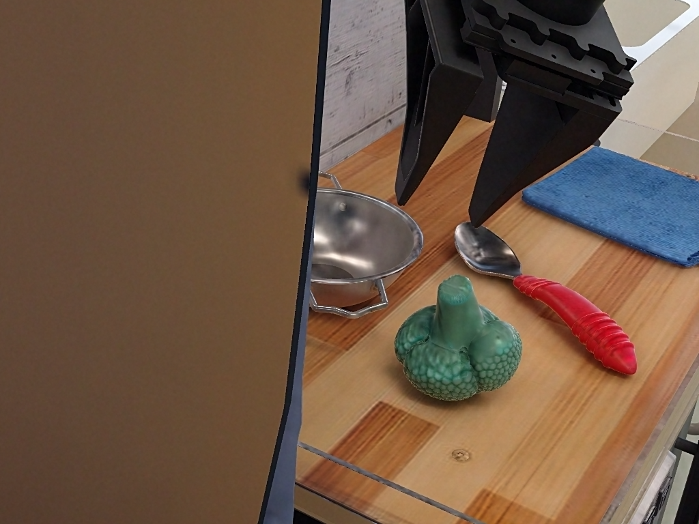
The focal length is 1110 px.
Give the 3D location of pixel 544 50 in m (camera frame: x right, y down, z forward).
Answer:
(0.079, -0.086, 0.453)

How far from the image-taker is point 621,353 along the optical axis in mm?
505

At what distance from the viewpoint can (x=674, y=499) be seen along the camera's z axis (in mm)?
1041

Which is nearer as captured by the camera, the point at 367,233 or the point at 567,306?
the point at 567,306

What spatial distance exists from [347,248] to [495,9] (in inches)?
6.90

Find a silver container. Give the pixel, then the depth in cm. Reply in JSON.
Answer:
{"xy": [378, 251], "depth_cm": 57.3}

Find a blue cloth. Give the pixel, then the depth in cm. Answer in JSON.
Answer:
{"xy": [640, 207], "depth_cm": 65.0}

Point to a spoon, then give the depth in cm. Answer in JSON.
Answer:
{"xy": [488, 244], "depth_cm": 59.7}

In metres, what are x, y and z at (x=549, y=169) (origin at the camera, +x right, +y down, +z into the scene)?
(0.089, -0.041, 0.496)

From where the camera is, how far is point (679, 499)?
1.091 meters

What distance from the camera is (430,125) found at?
0.469 m

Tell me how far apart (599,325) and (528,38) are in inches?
5.60

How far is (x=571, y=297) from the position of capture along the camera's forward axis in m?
0.533

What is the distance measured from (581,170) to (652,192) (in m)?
0.046

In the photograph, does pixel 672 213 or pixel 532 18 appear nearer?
pixel 532 18

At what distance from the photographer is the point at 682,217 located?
0.643m

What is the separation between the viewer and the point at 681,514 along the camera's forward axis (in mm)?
744

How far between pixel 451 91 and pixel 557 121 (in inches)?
2.16

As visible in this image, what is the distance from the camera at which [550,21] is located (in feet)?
1.512

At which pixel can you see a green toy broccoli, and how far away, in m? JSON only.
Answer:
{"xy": [484, 357], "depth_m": 0.459}
